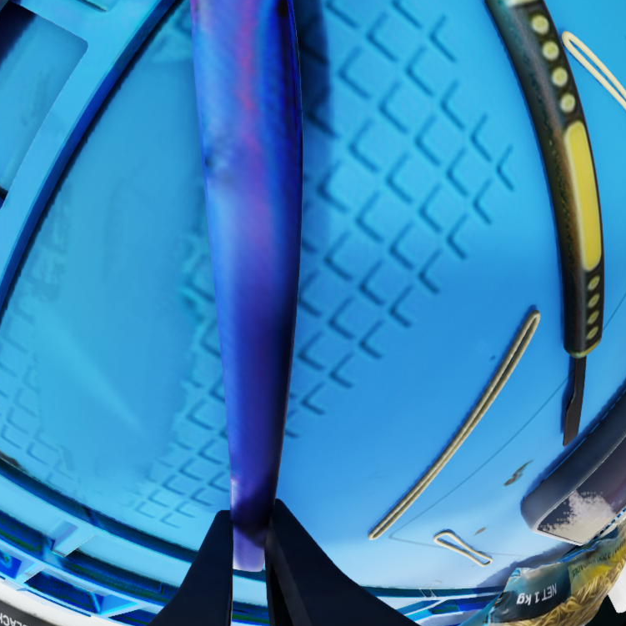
I need to know which of the black box at (17, 613) and the spot at pixel (221, 508) is farther from the camera. Answer in JSON.
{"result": "black box at (17, 613)"}
closer to camera: the phone at (551, 507) or the blue plastic pry stick at (252, 222)? Answer in JSON.
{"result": "blue plastic pry stick"}
Please compute the straight-line distance between the blue plastic pry stick at (252, 222) and the black box at (17, 613). Report lengths in inches. Answer in JSON.
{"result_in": 11.7}
In terms of distance from the camera, by what margin does the spot at pixel (358, 521) exceed the spot at pixel (518, 92)? Report lengths in inches. Answer in JSON.
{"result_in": 1.7}
For the log: distance between the phone at (551, 507) and the spot at pixel (235, 530)? Report lengths in inches. Answer in JSON.
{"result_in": 4.3}
Please give distance of the spot at pixel (221, 508) from the spot at pixel (518, 92). Report lengths in inches. Answer in JSON.
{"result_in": 4.3}
